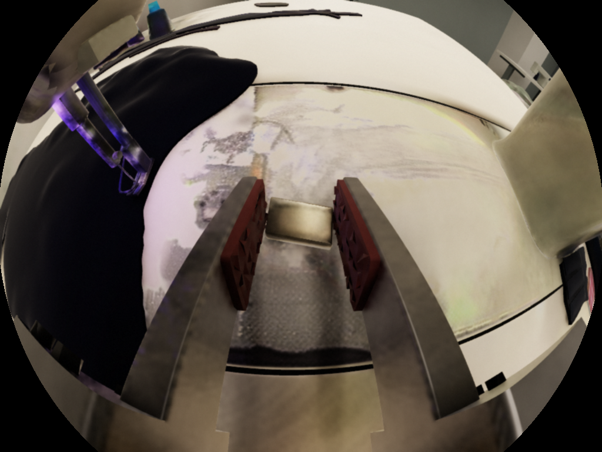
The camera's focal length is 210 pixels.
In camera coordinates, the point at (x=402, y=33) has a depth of 25.3 centimetres.
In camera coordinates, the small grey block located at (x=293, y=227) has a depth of 7.1 centimetres.
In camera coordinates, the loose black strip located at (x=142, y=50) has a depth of 23.2 centimetres.
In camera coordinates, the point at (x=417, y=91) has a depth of 14.5 centimetres.
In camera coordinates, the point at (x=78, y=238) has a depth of 8.0 centimetres.
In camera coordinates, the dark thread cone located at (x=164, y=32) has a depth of 27.0 centimetres.
